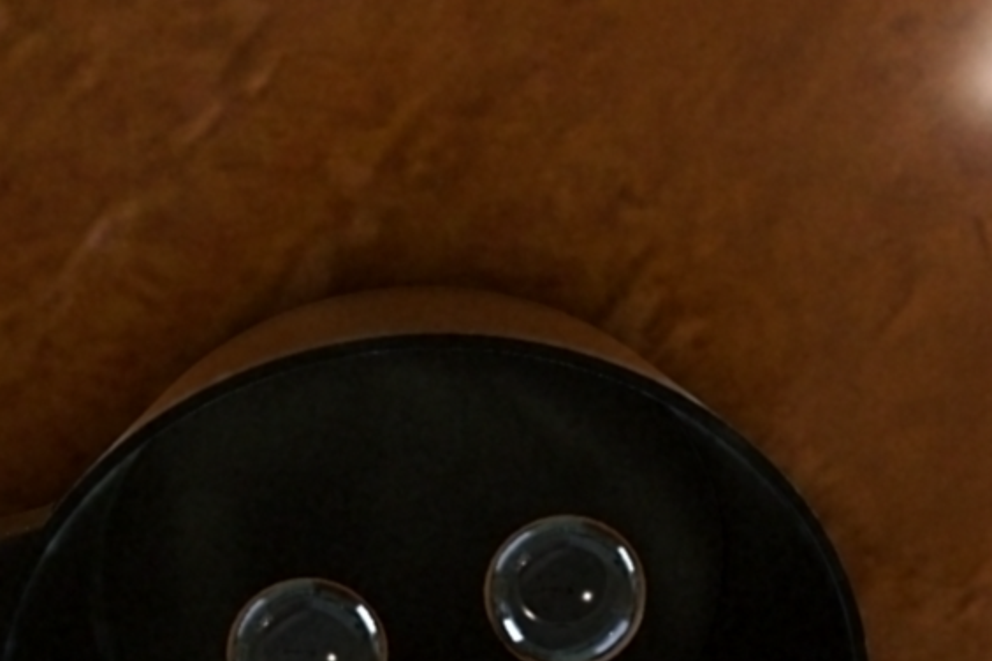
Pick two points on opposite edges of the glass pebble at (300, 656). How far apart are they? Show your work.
Physical span ≈ 1.8 cm
Edge pixels: (226, 656), (386, 656)
Span in the image = 386 - 226 = 160 px
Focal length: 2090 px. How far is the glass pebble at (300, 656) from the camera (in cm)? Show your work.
Distance from the camera = focal length × physical span / span in the image = 2090 × 1.8 / 160 = 23.5 cm
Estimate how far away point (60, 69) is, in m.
0.228
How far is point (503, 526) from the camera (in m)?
0.235
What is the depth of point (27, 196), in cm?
23.1
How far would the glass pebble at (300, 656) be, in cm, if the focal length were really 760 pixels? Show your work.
Distance from the camera = focal length × physical span / span in the image = 760 × 1.8 / 160 = 8.6 cm
